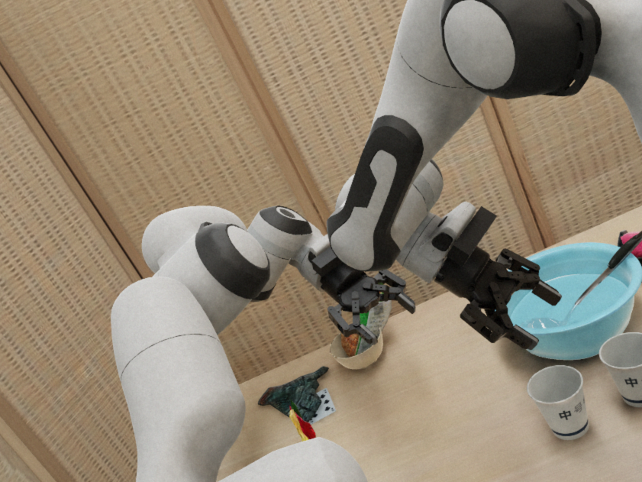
If I'm looking through this camera, how far away is the cream bowl at <359, 359>?
Answer: 1.30 m
Estimate depth: the surface at <626, 217>.
Answer: 1.40 m
How far from the camera would you say the dark crumpled cloth at <307, 405> is?
Answer: 1.29 m
Tell me how far into the scene the paper cup at <564, 398> sits, measured from the camera.
Answer: 0.99 m
Hey, which is nearer the camera, the surface at <250, 441> or the silver ladle at <624, 253>?
Answer: the silver ladle at <624, 253>
